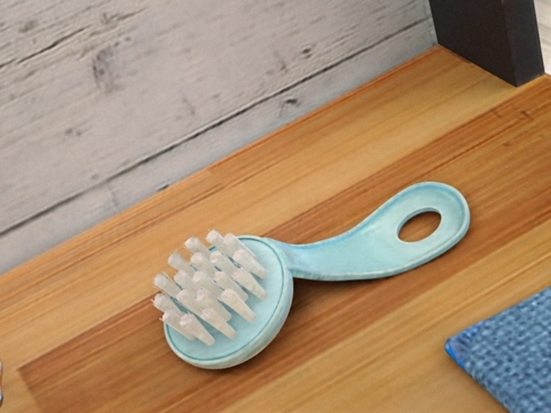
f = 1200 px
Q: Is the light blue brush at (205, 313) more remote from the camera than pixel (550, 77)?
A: no
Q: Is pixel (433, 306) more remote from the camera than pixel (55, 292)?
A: no
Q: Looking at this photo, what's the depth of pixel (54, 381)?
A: 14 inches
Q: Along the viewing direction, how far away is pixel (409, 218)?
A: 14 inches
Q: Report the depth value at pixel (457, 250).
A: 14 inches
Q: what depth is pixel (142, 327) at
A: 14 inches
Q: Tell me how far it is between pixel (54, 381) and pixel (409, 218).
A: 5 inches
